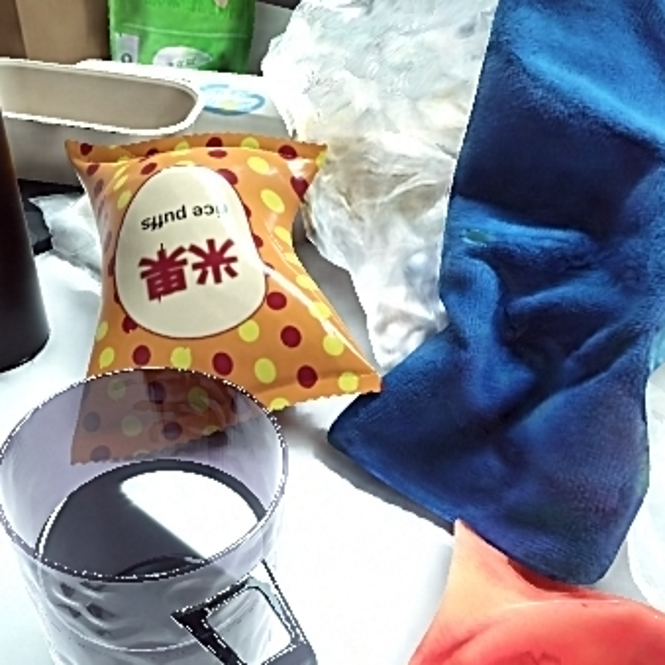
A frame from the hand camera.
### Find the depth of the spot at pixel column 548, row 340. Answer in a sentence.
The camera's distance to the spot at pixel column 548, row 340 comes out to 11.6 inches.

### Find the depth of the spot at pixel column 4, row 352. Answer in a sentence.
The camera's distance to the spot at pixel column 4, row 352 comes out to 13.5 inches.

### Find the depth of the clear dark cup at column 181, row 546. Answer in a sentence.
The camera's distance to the clear dark cup at column 181, row 546 comes out to 8.0 inches.

